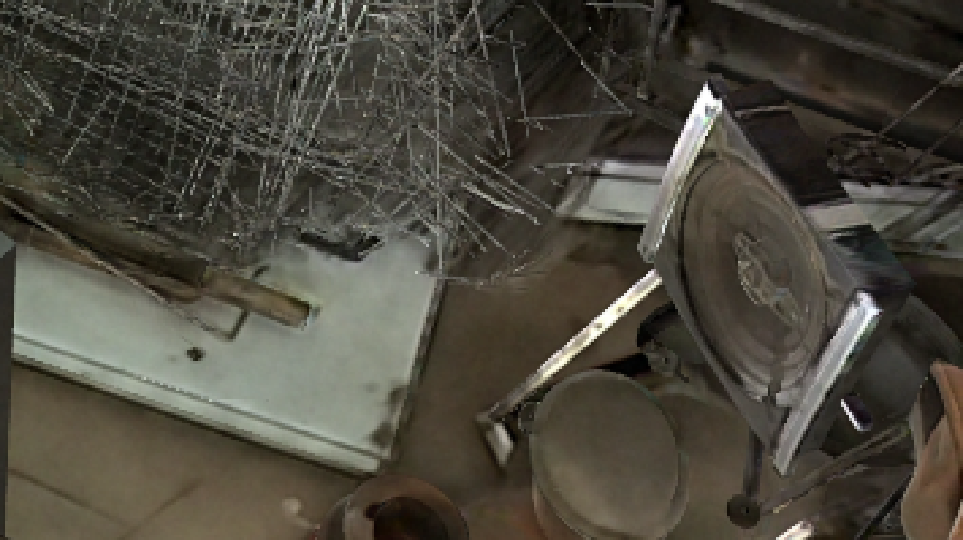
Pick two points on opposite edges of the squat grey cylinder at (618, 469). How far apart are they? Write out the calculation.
Physical size ≈ 17.5 cm
Opposite edges: (535, 486), (688, 456)
Apparent size = √((688 - 535)² + (486 - 456)²) = 156 px
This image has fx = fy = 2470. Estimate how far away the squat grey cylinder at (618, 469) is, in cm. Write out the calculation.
Distance = focal length · physical size / apparent size = 2470 · 17.5 / 156 = 277.1 cm
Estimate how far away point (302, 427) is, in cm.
287.0
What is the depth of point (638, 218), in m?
3.08
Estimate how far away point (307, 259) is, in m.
3.01
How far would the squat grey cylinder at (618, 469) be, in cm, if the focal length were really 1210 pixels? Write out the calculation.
Distance = focal length · physical size / apparent size = 1210 · 17.5 / 156 = 135.7 cm
